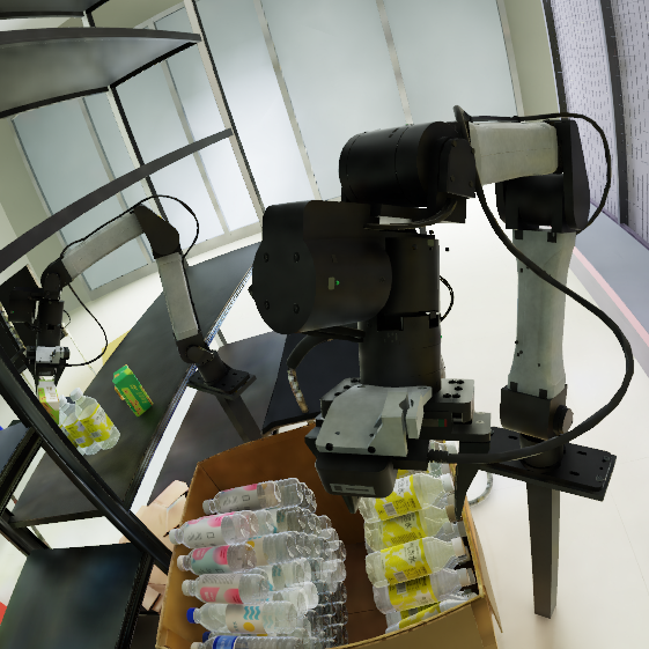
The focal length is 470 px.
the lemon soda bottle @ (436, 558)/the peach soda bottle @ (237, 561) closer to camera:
lemon soda bottle
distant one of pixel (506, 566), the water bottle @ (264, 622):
pixel (506, 566)
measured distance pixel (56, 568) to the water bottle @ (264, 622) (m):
0.616
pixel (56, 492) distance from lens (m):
1.008
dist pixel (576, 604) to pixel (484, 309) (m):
1.441
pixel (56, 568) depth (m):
0.922
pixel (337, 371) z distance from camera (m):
1.195
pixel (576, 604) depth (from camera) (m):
0.813
